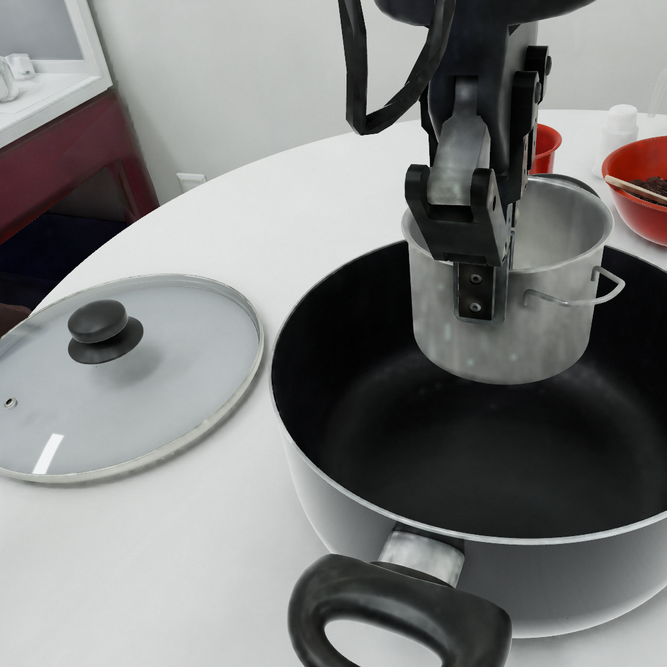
### How far is the wooden spoon at x=660, y=198 located from the glass pot lid at x=144, y=369?
1) 28.1 centimeters 2) 46.5 centimeters
2

### Please identify which of point x=594, y=135 and the wooden spoon at x=660, y=198 is nearest the camera.
1) point x=594, y=135 2) the wooden spoon at x=660, y=198
2

### Need to know the nearer one: the glass pot lid at x=144, y=369 or point x=595, y=111.
1) point x=595, y=111 2) the glass pot lid at x=144, y=369
2

### point x=520, y=656 vs point x=400, y=414, which is further away
1) point x=520, y=656 2) point x=400, y=414
2

### Is point x=510, y=331 out past 70 centimeters from the camera?
1) No 2) Yes
1

### Taking depth into account, what's the distance between point x=464, y=119 and point x=400, y=414?
1) 42.5 centimeters 2) 29.0 centimeters
2

### How far does the camera sit from point x=464, y=119?
1) 36.8 centimeters 2) 19.0 centimeters
2

### Need depth of point x=630, y=403 from the camera.
1) 14.8 centimeters 2) 71.5 centimeters 3) 42.3 centimeters 4) 25.0 centimeters
3

